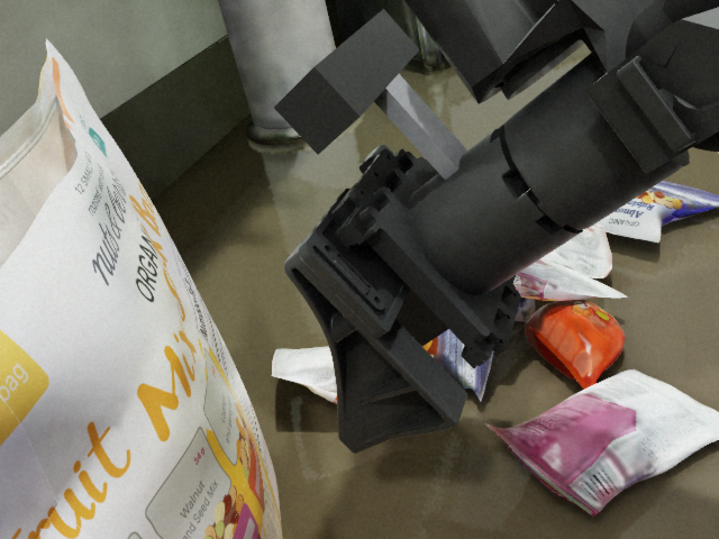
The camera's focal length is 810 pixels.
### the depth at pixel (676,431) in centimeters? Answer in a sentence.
From the viewpoint of this photo, pixel (676,431) is 44 cm away.

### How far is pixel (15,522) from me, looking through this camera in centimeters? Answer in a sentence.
The camera's distance to pixel (15,522) comes out to 23 cm.

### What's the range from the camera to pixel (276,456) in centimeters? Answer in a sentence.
The depth of pixel (276,456) is 51 cm.

